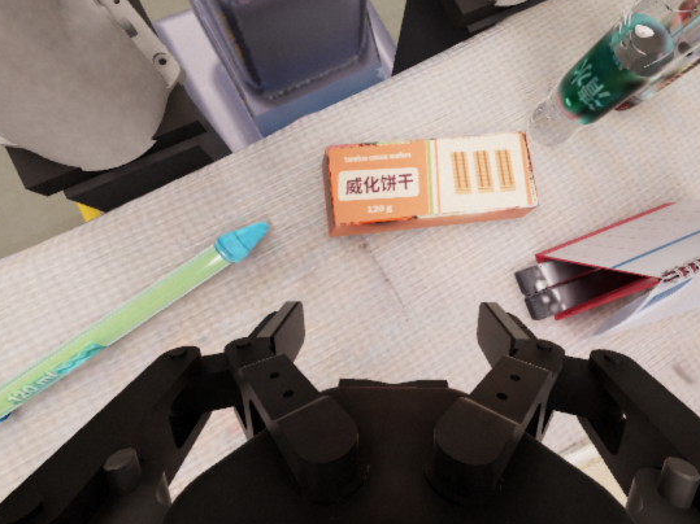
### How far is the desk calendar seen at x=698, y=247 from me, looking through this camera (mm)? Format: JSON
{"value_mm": 217}

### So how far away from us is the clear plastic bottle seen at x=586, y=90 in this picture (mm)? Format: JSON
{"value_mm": 256}

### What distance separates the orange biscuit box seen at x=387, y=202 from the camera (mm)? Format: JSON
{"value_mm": 305}

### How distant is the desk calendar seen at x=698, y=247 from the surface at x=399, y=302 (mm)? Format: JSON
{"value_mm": 264}

